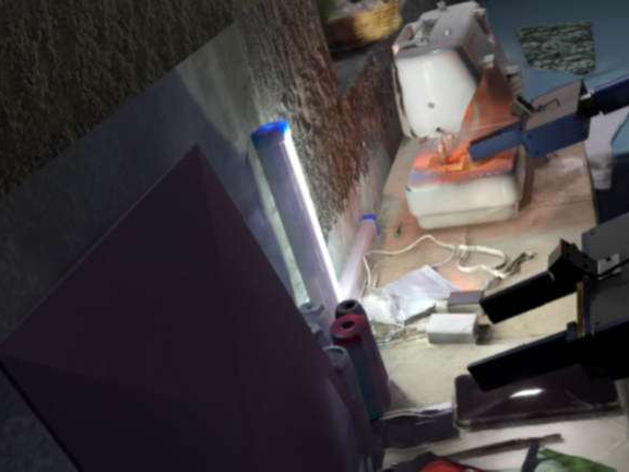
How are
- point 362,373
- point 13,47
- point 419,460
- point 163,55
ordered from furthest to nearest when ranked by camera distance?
point 362,373
point 419,460
point 163,55
point 13,47

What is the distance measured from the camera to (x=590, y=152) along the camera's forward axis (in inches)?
67.81

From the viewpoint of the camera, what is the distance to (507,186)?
4.019 feet

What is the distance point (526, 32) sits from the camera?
2.717 metres

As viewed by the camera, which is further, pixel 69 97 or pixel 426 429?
pixel 426 429

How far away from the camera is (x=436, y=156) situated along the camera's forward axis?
1350 mm

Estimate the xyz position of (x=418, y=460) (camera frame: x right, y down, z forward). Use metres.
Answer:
(0.108, 0.233, 0.827)

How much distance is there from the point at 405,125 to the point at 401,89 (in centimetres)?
6.6

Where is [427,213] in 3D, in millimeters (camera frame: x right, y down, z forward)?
(181, -36, 1280)

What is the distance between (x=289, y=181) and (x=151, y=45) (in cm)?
26.7

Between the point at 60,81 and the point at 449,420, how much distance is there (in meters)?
0.543

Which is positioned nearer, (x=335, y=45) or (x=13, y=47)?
(x=13, y=47)

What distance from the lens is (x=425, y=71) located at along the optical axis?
1.190 metres

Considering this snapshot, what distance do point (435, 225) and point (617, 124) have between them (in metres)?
0.750

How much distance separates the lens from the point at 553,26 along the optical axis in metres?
2.690

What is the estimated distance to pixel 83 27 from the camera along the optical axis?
2.079ft

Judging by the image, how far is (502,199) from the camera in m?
1.235
